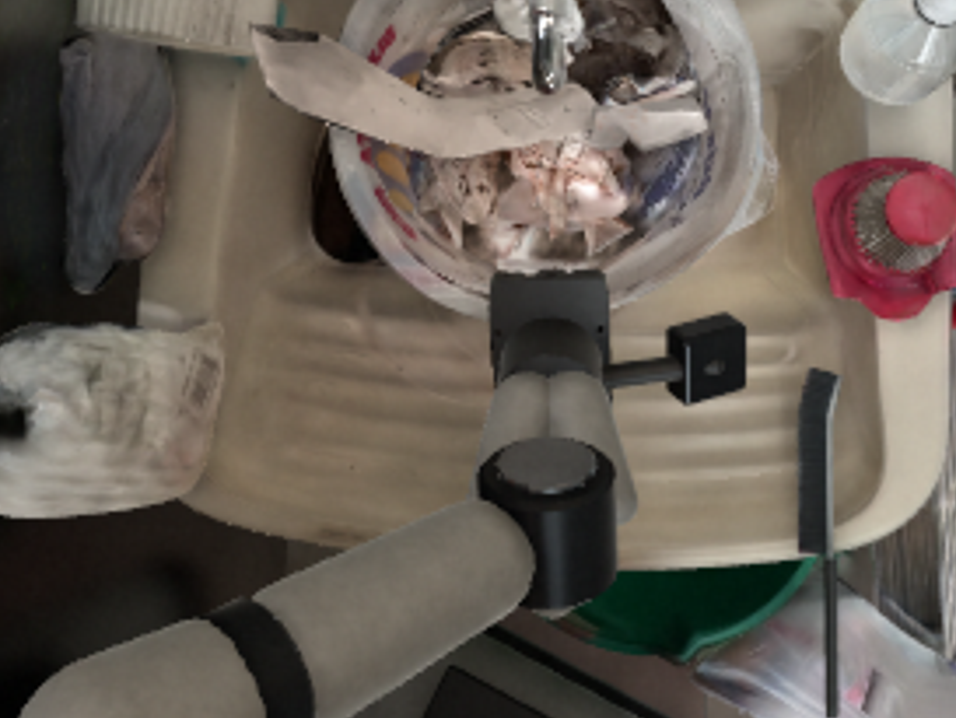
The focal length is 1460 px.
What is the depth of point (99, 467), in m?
0.895
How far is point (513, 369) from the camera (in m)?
0.771
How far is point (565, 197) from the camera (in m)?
0.936
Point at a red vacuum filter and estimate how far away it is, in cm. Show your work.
Pixel: (891, 260)
Edge pixels: (887, 157), (887, 322)
Span in the image = 322 - 157 = 165 px
Actual span ~ 11.4 cm
Depth = focal length * actual span / span in the image = 1460 * 11.4 / 165 = 100.9 cm
